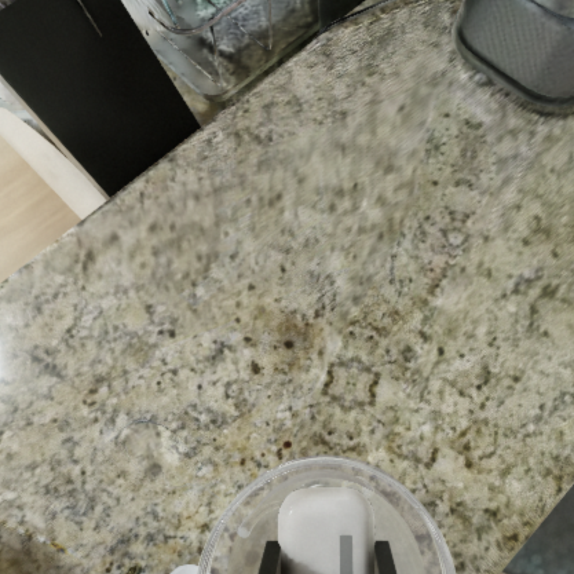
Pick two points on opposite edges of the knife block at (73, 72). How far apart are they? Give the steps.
True span ≈ 13.4 cm
Edge pixels: (21, 105), (140, 30)
Span in pixels = sqrt((140 - 21)^2 + (105 - 30)^2) = 141 px
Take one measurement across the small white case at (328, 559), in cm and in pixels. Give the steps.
True span ≈ 4.1 cm
Edge pixels: (281, 559), (374, 559)
Span in pixels = 374 - 281 = 93 px
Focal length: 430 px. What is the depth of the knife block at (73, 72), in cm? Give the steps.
Distance from the camera = focal length * true span / span in pixels = 430 * 13.4 / 141 = 40.9 cm
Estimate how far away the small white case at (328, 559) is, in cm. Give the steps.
Distance from the camera = focal length * true span / span in pixels = 430 * 4.1 / 93 = 19.0 cm
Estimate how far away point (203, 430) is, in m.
0.37
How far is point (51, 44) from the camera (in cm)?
38.7
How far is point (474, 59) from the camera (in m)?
0.46
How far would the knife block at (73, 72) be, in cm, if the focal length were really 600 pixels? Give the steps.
Distance from the camera = focal length * true span / span in pixels = 600 * 13.4 / 141 = 57.0 cm
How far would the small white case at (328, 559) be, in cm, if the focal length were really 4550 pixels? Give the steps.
Distance from the camera = focal length * true span / span in pixels = 4550 * 4.1 / 93 = 200.6 cm
